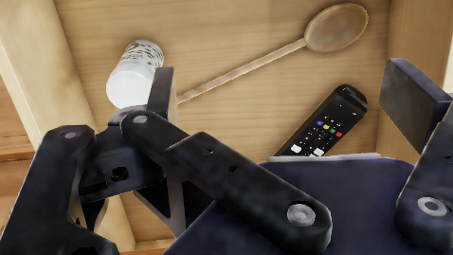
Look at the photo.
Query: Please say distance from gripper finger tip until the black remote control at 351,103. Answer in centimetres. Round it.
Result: about 26 centimetres
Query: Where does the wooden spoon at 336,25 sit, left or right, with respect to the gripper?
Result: right
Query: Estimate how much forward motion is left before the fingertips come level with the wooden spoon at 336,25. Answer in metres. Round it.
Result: about 0.21 metres
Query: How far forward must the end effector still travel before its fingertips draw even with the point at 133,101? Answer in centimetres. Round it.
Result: about 14 centimetres
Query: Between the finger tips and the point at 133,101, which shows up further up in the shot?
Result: the finger tips
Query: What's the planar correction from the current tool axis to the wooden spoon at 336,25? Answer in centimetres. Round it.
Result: 10 centimetres right, 5 centimetres down
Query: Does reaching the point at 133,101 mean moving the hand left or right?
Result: left
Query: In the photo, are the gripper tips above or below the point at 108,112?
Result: above
